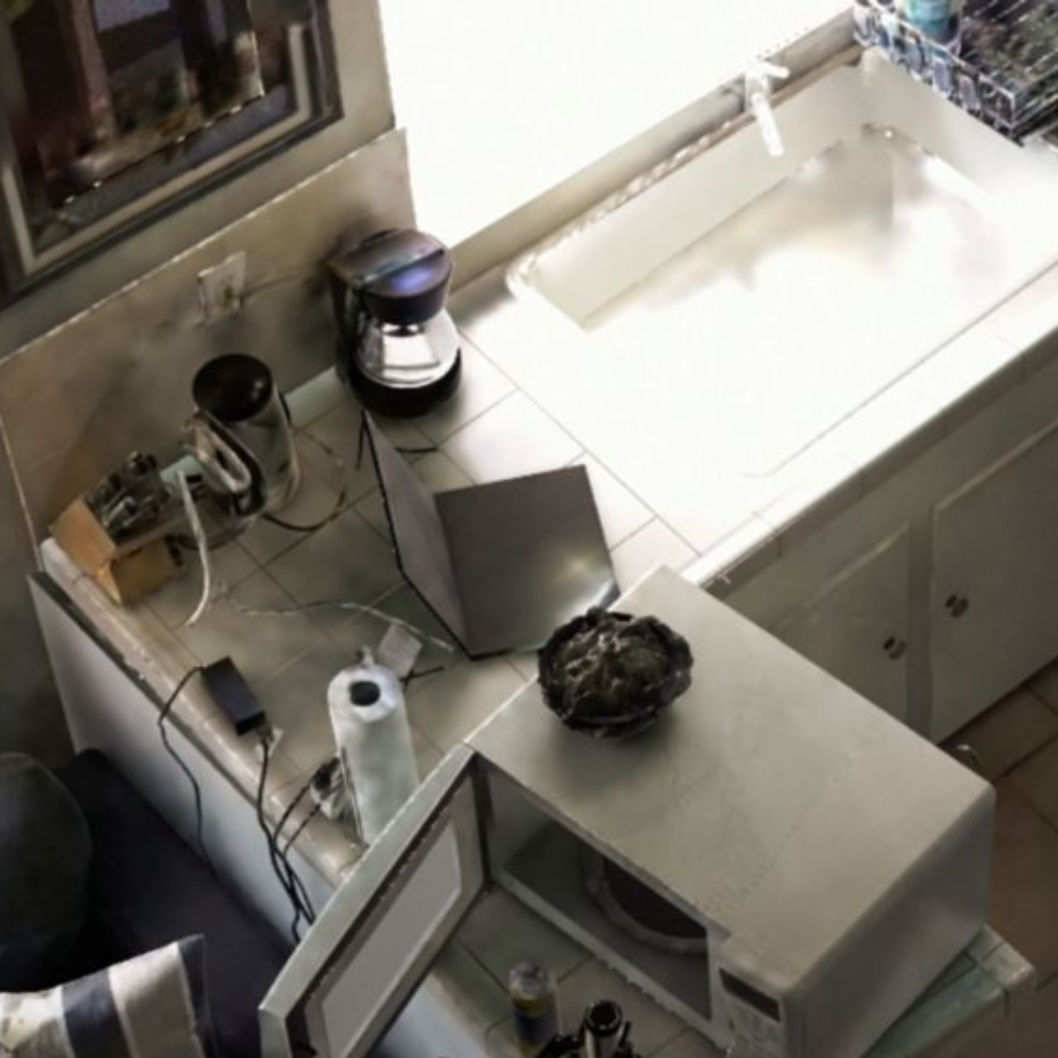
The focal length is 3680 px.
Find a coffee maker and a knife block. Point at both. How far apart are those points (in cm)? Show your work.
Coffee maker: at (418, 358), depth ≈ 504.2 cm
Knife block: at (102, 529), depth ≈ 481.6 cm
Gap across the image ≈ 47.2 cm
Depth gap = 504.2 − 481.6 = 22.6 cm
Straight-line distance = √(gap across the image² + depth gap²) = √(47.2² + 22.6²) = 52.3 cm
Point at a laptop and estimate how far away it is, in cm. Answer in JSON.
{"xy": [461, 562], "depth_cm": 493.9}
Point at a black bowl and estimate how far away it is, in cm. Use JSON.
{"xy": [618, 675], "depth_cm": 433.7}
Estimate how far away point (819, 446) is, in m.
5.04
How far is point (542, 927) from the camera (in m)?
4.59
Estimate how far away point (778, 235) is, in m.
5.53
